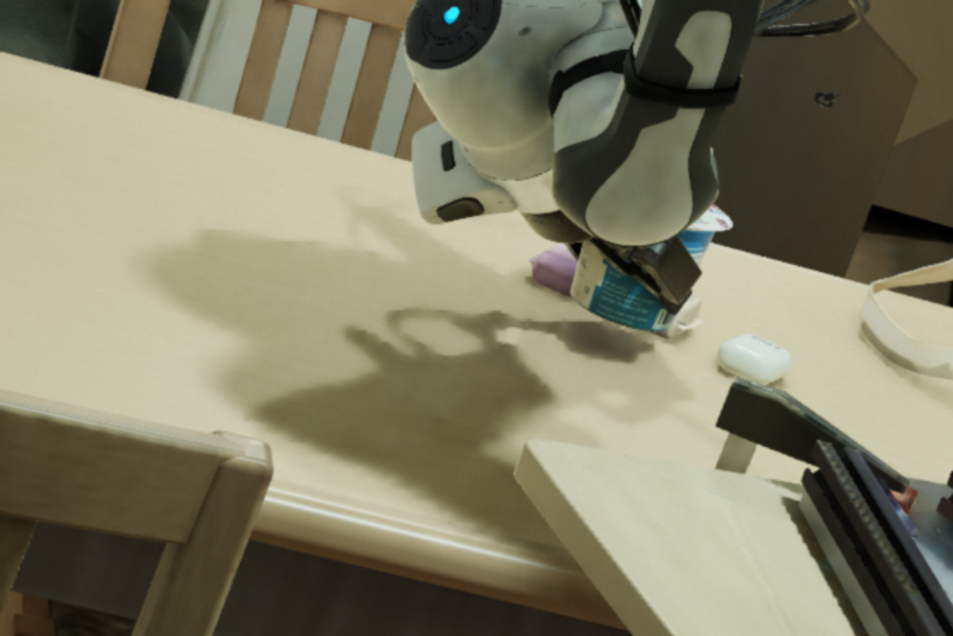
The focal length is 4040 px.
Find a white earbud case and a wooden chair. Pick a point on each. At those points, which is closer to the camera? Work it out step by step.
White earbud case: pixel (754, 354), depth ≈ 276.4 cm
Wooden chair: pixel (107, 460), depth ≈ 200.5 cm
Comparison: 200.5 < 276.4
Answer: wooden chair
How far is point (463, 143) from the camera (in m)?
2.55
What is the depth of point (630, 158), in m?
2.40
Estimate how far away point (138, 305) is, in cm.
250.0
